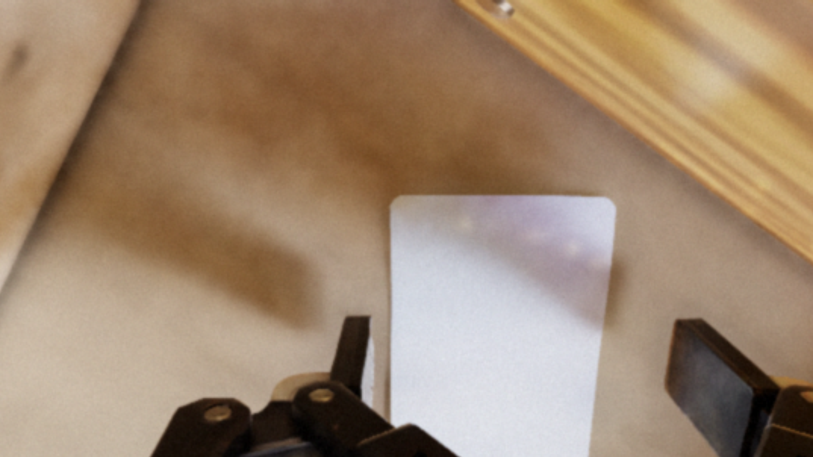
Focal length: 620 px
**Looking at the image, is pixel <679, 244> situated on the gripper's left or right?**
right

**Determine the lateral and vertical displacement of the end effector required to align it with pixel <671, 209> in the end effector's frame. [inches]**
right by 1.6 in and up by 1.4 in

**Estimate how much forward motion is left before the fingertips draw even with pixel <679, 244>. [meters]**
approximately 0.005 m

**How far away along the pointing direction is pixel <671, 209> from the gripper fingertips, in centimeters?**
approximately 0.5 cm

